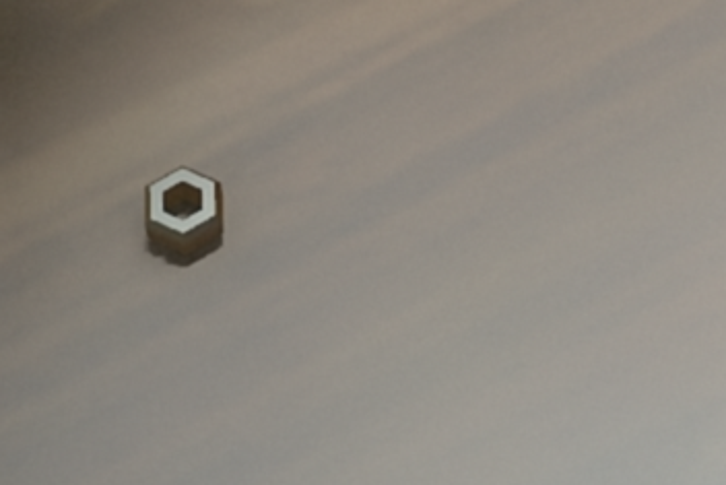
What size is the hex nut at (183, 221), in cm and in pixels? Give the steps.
True size ≈ 1.0 cm
Edge pixels: (183, 165), (183, 253)
Apparent size = 253 - 165 = 88 px
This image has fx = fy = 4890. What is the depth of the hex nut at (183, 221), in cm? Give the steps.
Distance = focal length · true size / apparent size = 4890 · 1.0 / 88 = 55.6 cm
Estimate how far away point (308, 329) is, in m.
0.550
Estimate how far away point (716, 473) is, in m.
0.541
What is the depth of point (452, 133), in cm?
56.3
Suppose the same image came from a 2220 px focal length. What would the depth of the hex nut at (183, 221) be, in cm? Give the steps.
Distance = focal length · true size / apparent size = 2220 · 1.0 / 88 = 25.2 cm
